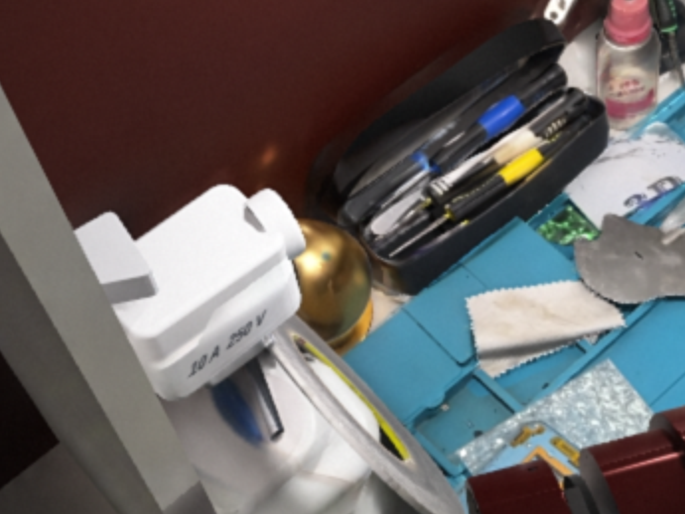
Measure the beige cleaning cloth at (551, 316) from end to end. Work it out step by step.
Physical span ~ 7.4 cm
Endpoints: (474, 338), (609, 301)
Span in the image = sqrt((609 - 474)**2 + (338 - 301)**2) = 140 px
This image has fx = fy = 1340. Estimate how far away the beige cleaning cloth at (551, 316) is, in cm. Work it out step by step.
Depth = focal length * physical span / span in the image = 1340 * 7.4 / 140 = 70.8 cm
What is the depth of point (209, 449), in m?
0.59
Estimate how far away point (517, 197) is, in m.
0.71
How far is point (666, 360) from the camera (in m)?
0.66
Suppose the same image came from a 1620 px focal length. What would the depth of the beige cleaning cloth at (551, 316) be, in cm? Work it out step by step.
Depth = focal length * physical span / span in the image = 1620 * 7.4 / 140 = 85.6 cm
